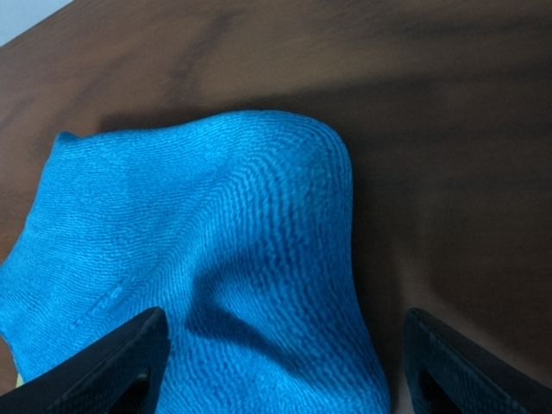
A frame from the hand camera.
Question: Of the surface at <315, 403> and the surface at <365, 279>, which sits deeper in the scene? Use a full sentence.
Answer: Comparing the surface at <315, 403> with the surface at <365, 279>, the object at greater depth is the surface at <365, 279>.

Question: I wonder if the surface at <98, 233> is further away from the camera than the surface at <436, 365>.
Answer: Yes

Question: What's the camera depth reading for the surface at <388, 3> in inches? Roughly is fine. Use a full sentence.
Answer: The surface at <388, 3> sits 5 inches from the camera.

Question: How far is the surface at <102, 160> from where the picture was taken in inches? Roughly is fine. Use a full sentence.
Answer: Seen from the camera, the surface at <102, 160> lies at a depth of 6 inches.

